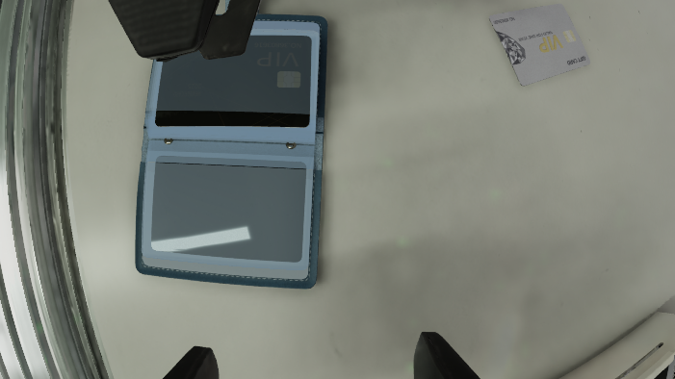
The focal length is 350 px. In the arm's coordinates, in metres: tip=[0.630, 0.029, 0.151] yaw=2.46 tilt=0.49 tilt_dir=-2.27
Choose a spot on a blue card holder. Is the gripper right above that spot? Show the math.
Blue card holder: at (235, 223)
Going straight down, the gripper lands at: (304, 288)
Offset right in the image ~ -0.036 m
Offset up in the image ~ 0.036 m
Image right, in the arm's axes = (cos(yaw), sin(yaw)) = (cos(2.46), sin(2.46)) = (-0.777, 0.630)
Image up, in the arm's axes = (-sin(yaw), cos(yaw)) = (-0.630, -0.777)
Move = offset right * image right + offset up * image up = -0.036 * (-0.777, 0.630) + 0.036 * (-0.630, -0.777) = (0.005, -0.051) m
Goal = tip + move = (0.630, 0.029) + (0.005, -0.051) = (0.635, -0.022) m
Length of the move = sqrt(0.005**2 + (-0.051)**2) = 0.051 m
Lined up (within 0.02 m)? 0.051 >= 0.02, so no
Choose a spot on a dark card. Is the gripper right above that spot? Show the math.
Dark card: at (246, 121)
Going straight down, the gripper lands at: (304, 288)
Offset right in the image ~ -0.029 m
Offset up in the image ~ 0.090 m
Image right, in the arm's axes = (cos(yaw), sin(yaw)) = (cos(2.46), sin(2.46)) = (-0.777, 0.630)
Image up, in the arm's axes = (-sin(yaw), cos(yaw)) = (-0.630, -0.777)
Move = offset right * image right + offset up * image up = -0.029 * (-0.777, 0.630) + 0.090 * (-0.630, -0.777) = (-0.034, -0.088) m
Goal = tip + move = (0.630, 0.029) + (-0.034, -0.088) = (0.596, -0.059) m
Length of the move = sqrt((-0.034)**2 + (-0.088)**2) = 0.094 m
Lined up (within 0.02 m)? 0.094 >= 0.02, so no
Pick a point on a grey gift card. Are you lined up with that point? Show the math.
Grey gift card: at (539, 32)
Going straight down, the gripper lands at: (304, 288)
Offset right in the image ~ 0.175 m
Offset up in the image ~ 0.164 m
Image right, in the arm's axes = (cos(yaw), sin(yaw)) = (cos(2.46), sin(2.46)) = (-0.777, 0.630)
Image up, in the arm's axes = (-sin(yaw), cos(yaw)) = (-0.630, -0.777)
Move = offset right * image right + offset up * image up = 0.175 * (-0.777, 0.630) + 0.164 * (-0.630, -0.777) = (-0.239, -0.017) m
Goal = tip + move = (0.630, 0.029) + (-0.239, -0.017) = (0.391, 0.012) m
Length of the move = sqrt((-0.239)**2 + (-0.017)**2) = 0.240 m
Lined up (within 0.02 m)? 0.240 >= 0.02, so no
